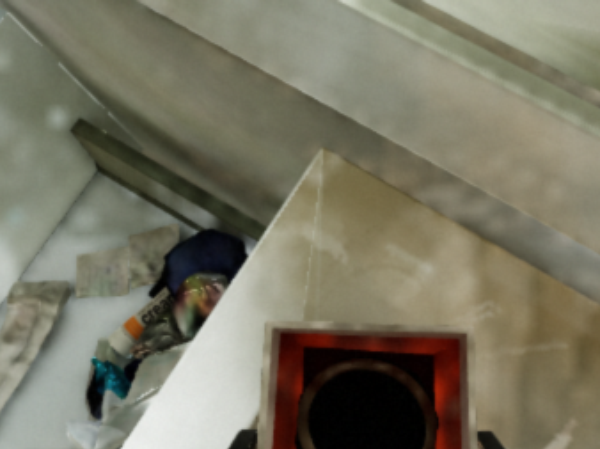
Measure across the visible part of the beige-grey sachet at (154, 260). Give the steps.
Physical span ≈ 6.1 cm
Endpoints: (153, 229), (155, 283)
Span in the image = √((155 − 153)² + (283 − 229)²) = 54 px
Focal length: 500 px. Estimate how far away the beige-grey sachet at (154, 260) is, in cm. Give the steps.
Distance = focal length × physical span / span in the image = 500 × 6.1 / 54 = 56.5 cm
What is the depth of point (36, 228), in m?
0.526
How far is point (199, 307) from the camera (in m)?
0.474
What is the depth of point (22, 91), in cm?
43.0
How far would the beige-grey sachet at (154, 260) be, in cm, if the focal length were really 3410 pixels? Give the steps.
Distance = focal length × physical span / span in the image = 3410 × 6.1 / 54 = 385.2 cm
